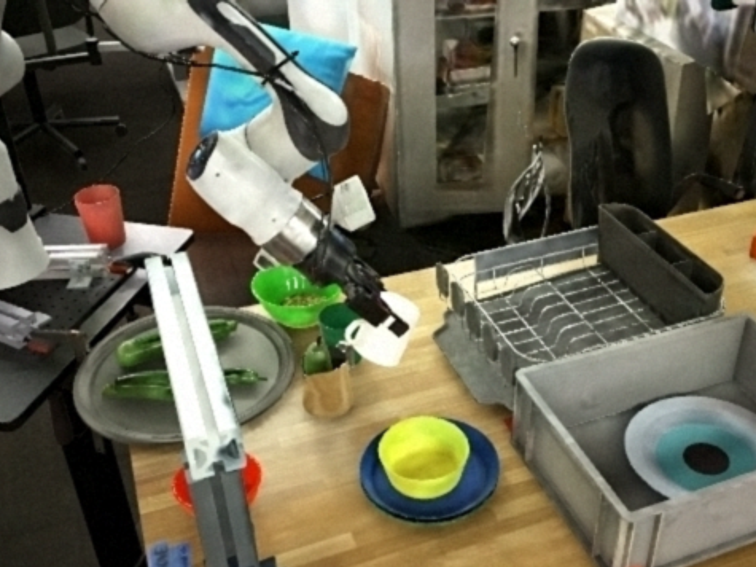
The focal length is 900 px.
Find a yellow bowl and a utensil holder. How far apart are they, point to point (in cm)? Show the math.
Yellow bowl: at (432, 459), depth ≈ 124.0 cm
Utensil holder: at (624, 247), depth ≈ 151.5 cm
Gap in the image plane ≈ 43.4 cm
Depth gap = 151.5 - 124.0 = 27.5 cm
Distance = √(gap in the image plane² + depth gap²) = √(43.4² + 27.5²) = 51.4 cm
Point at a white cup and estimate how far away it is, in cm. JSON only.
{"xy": [370, 336], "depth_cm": 124.0}
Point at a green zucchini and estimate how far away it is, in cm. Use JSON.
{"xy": [126, 355], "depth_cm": 140.3}
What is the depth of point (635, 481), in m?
1.224
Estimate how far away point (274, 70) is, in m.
1.107
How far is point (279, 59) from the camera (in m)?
1.123
